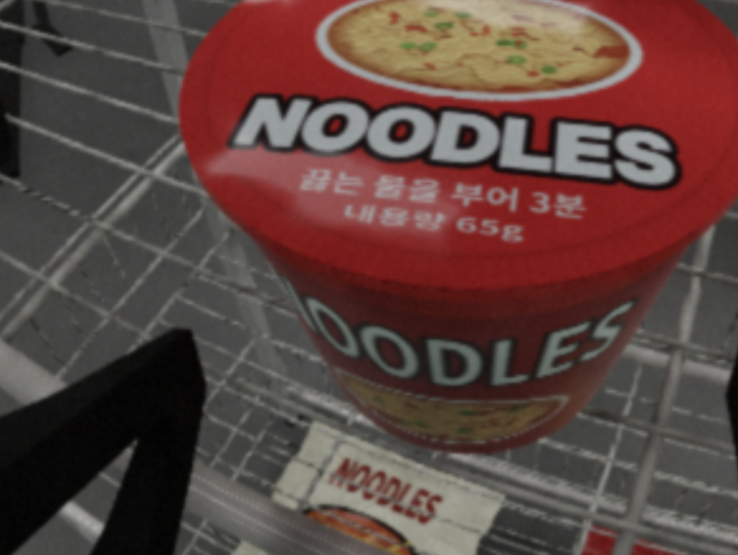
### How much distance lies between the red container at pixel (556,120) and the spot at pixel (323,280), point to point (cm)?
Roughly 3.9 cm.

### Along the viewing direction, how far away is the red container at pixel (556,120) (cm)?
Roughly 9.6 cm.

### Along the viewing direction, how far away is the spot at pixel (523,285) (cm)?
Roughly 8.0 cm.

### Is it the case that the spot at pixel (437,34) is closer to the camera than the spot at pixel (44,92)? True or false?
True.

### camera to the spot at pixel (323,280) distance pls
Measure in cm.
Roughly 9.6 cm.

### How far away does the spot at pixel (323,26) sit from the point where this was shot (cm)?
Roughly 11.6 cm.

### So is the spot at pixel (465,244) further from the camera than 4 cm, would you say? True or false?
True.

### Find the distance between the spot at pixel (561,272) and the camera. Measure in cm.
Roughly 8.0 cm.

